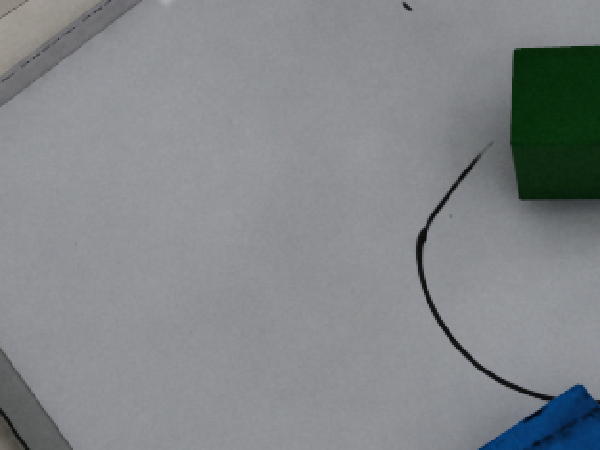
estimated depth of the surface at (x=386, y=43): 661 mm
the surface at (x=390, y=441) camera range: 567 mm
depth of the green cube at (x=574, y=98): 568 mm
